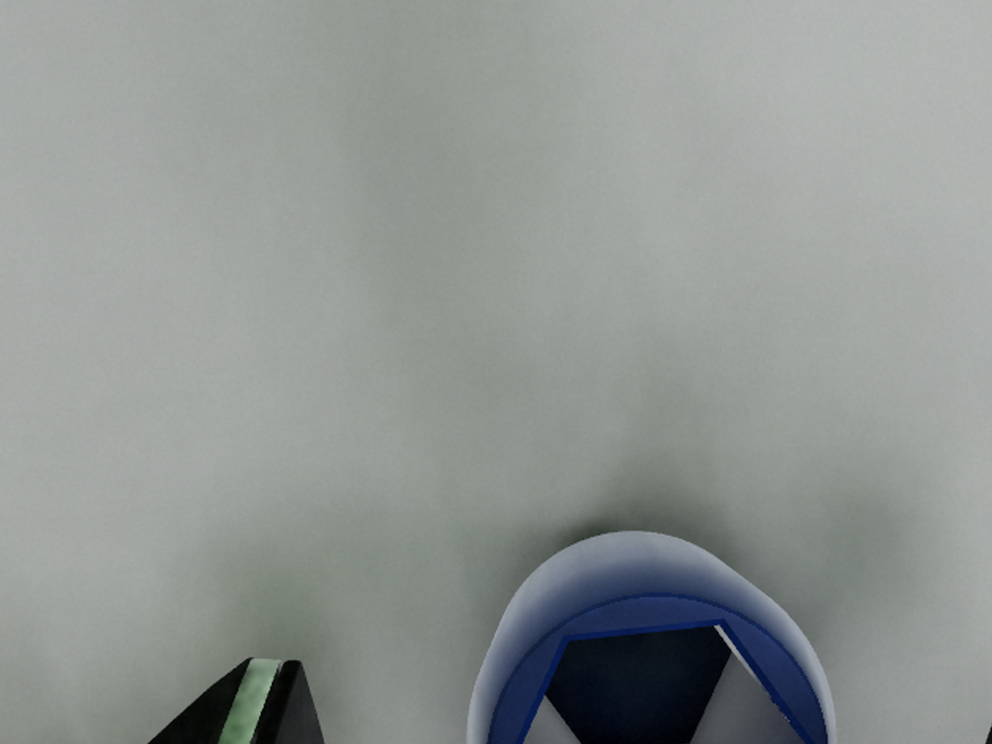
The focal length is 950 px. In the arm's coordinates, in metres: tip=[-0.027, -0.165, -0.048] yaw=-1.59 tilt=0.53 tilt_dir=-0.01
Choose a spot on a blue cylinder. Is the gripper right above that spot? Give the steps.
Blue cylinder: pixel (763, 725)
Spot straight below the gripper: (627, 627)
Gap right in the picture ≈ 0.014 m
Gap up in the picture ≈ -0.006 m
Picture right, in the arm's axes = (cos(yaw), sin(yaw)) = (cos(-1.59), sin(-1.59)) = (-0.019, -1.000)
Picture up, in the arm's axes = (-sin(yaw), cos(yaw)) = (1.000, -0.019)
Move = gap right * picture right + gap up * picture up = 0.014 * (-0.019, -1.000) + (-0.006) * (1.000, -0.019) = (-0.006, -0.014) m
Target = tip + move = (-0.027, -0.165) + (-0.006, -0.014) = (-0.033, -0.179) m
Distance to move = sqrt((-0.006)^2 + (-0.014)^2) = 0.015 m
Lined up (within 0.02 m)? 0.015 < 0.02, so yes
